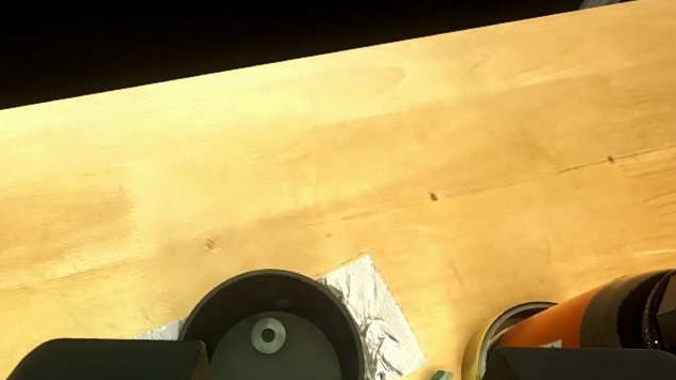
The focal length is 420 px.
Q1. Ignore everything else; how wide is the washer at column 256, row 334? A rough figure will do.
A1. Best guess: 2cm.

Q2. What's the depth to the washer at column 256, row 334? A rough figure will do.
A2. Its depth is about 24cm.

